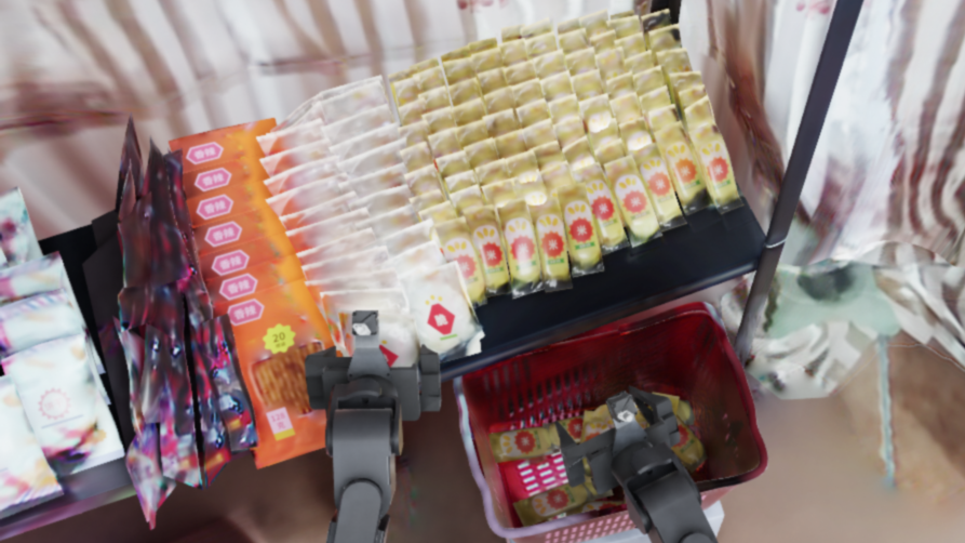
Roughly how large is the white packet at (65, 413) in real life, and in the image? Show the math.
Real size: about 15.4 cm
Edge pixels: (39, 344), (86, 469)
Apparent size = sqrt((86 - 39)^2 + (469 - 344)^2) = 134 px
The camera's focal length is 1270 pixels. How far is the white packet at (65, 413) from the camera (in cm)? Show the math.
Distance from the camera = focal length * real size / apparent size = 1270 * 15.4 / 134 = 146.0 cm
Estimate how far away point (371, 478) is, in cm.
128.6
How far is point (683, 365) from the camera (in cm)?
178.1
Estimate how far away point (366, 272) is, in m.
1.486
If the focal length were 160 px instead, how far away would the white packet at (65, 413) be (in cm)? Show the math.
Distance from the camera = focal length * real size / apparent size = 160 * 15.4 / 134 = 18.4 cm
